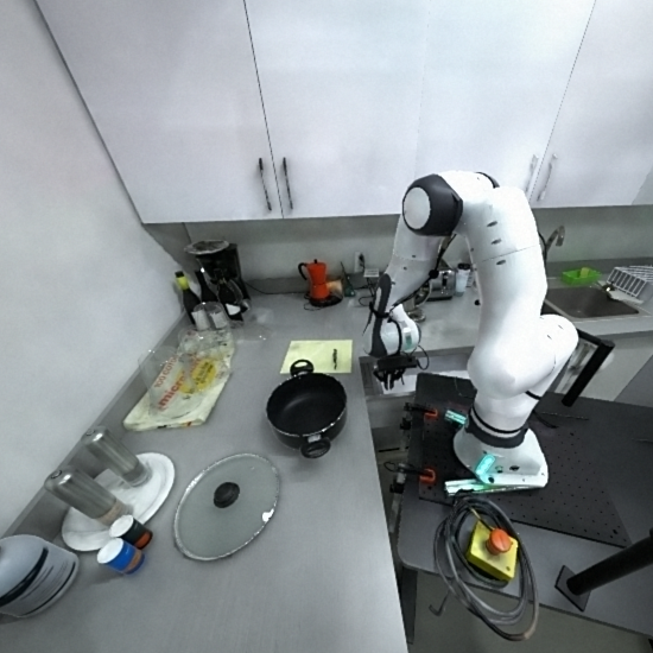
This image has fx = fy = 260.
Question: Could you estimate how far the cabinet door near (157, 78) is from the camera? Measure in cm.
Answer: The cabinet door near (157, 78) sits about 93 cm away.

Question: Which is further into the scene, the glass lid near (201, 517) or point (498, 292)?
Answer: My answer is the glass lid near (201, 517).

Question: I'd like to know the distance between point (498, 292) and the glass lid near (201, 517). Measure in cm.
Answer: Somewhere around 81 cm.

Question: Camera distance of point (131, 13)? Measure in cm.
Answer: That's 86 cm.

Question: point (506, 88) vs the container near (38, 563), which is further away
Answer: Point (506, 88) sits farther back.

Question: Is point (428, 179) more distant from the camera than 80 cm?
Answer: No

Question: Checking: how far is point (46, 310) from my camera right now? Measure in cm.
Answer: Roughly 79 cm from the viewpoint.

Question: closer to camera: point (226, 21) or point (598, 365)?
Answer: I'd say point (598, 365).

